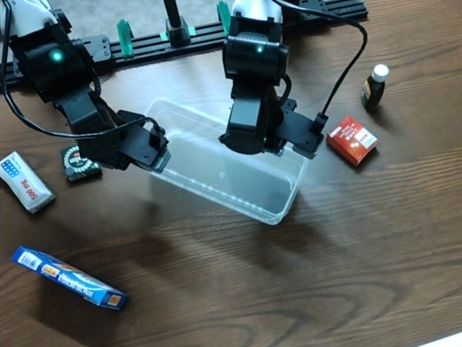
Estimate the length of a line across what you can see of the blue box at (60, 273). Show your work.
Real size ≈ 19.2 cm
Opposite edges: (16, 250), (122, 305)
Size in pixels = √((122 − 16)² + (305 − 250)²) = 119 px
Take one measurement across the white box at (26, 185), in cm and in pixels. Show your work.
Real size ≈ 12.2 cm
Opposite edges: (5, 158), (43, 206)
Size in pixels = √((43 − 5)² + (206 − 158)²) = 61 px
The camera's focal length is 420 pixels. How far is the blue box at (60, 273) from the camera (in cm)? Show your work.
Depth = focal length × real size ÷ size in pixels = 420 × 19.2 ÷ 119 = 67.8 cm
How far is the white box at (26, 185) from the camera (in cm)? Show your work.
Depth = focal length × real size ÷ size in pixels = 420 × 12.2 ÷ 61 = 84.0 cm
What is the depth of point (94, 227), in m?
0.81
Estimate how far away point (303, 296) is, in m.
0.79
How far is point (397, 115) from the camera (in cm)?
94.0
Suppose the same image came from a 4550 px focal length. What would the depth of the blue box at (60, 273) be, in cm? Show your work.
Depth = focal length × real size ÷ size in pixels = 4550 × 19.2 ÷ 119 = 734.1 cm
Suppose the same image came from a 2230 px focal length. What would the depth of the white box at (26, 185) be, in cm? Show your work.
Depth = focal length × real size ÷ size in pixels = 2230 × 12.2 ÷ 61 = 446.0 cm
